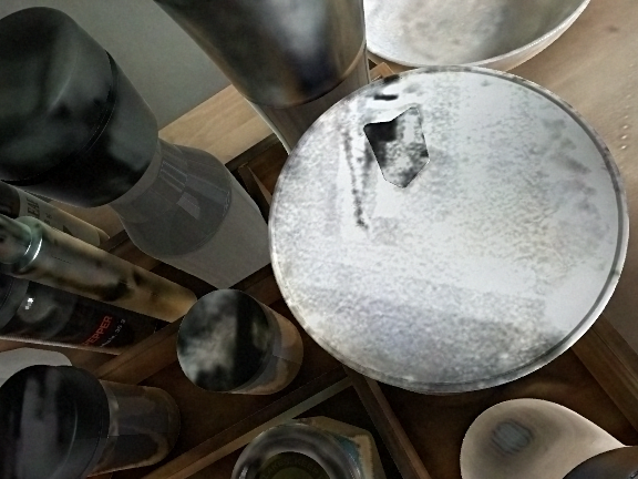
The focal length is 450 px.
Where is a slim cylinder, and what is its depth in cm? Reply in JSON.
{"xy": [81, 265], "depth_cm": 18.9}
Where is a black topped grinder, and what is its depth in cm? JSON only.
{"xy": [38, 63], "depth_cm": 12.1}
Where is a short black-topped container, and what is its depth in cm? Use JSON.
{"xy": [106, 421], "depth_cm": 19.2}
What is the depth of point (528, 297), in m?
0.10
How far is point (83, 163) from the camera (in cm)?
13.1
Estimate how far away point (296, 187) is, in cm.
12.5
